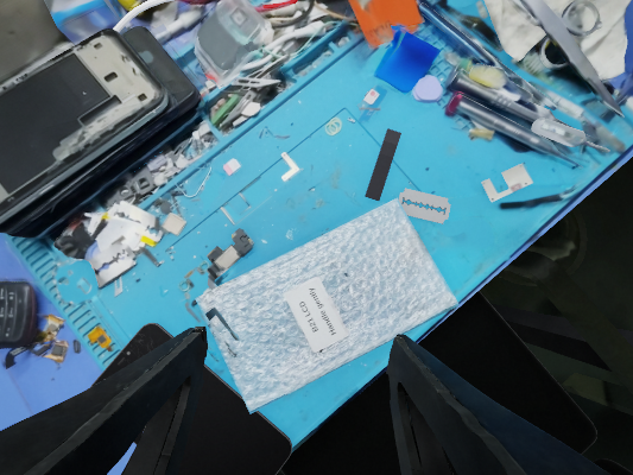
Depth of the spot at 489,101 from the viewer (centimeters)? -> It's about 24cm away.
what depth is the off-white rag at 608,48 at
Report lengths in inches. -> 9in.
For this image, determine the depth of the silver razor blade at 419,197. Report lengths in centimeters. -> I'd say 23cm.
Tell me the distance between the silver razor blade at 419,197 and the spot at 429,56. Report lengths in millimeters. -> 118mm
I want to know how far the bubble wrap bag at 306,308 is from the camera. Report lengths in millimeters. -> 217mm from the camera.
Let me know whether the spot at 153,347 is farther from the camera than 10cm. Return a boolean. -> true
